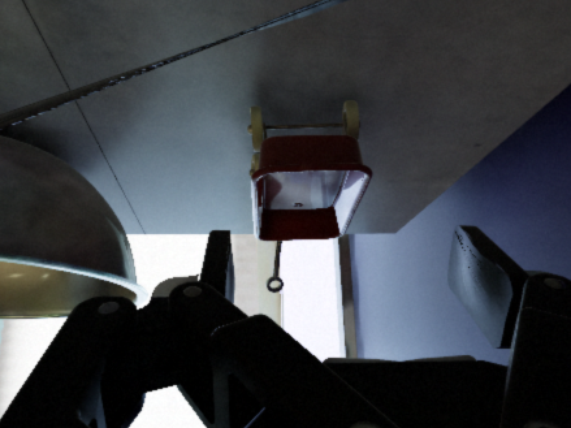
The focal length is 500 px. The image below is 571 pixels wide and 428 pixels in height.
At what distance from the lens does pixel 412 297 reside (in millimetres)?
499

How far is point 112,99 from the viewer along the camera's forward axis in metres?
0.22

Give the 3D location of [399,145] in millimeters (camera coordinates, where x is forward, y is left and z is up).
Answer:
(283, -63, 38)

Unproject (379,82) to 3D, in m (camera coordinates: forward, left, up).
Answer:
(0.222, -0.041, 0.058)

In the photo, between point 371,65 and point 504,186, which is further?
point 504,186

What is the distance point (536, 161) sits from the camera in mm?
296

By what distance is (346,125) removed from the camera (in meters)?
0.23

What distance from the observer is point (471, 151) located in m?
0.29

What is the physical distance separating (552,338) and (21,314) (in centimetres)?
34.6

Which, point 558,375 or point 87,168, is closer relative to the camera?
point 558,375

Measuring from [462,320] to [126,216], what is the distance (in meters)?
0.27

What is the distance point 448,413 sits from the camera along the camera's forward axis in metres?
0.08

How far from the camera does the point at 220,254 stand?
0.14m

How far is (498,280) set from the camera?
0.13 m

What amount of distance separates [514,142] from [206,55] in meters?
0.21

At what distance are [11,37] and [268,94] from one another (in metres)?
0.10

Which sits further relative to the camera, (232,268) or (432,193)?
(432,193)
